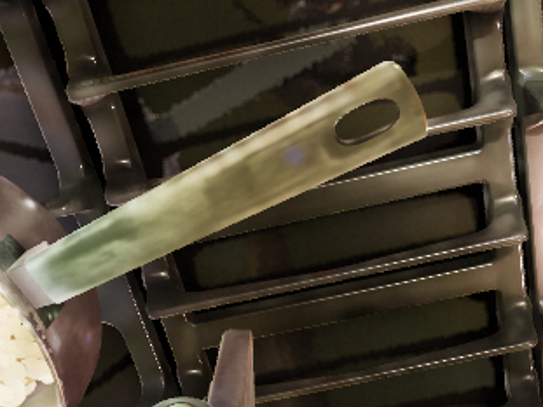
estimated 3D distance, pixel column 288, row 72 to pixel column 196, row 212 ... 152 millimeters
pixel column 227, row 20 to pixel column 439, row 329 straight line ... 218 millimeters
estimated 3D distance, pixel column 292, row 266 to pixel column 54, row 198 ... 136 millimeters
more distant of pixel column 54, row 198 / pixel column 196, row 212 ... Pixel column 54, row 198
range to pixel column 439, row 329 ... 411 millimeters
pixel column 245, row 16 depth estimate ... 359 millimeters
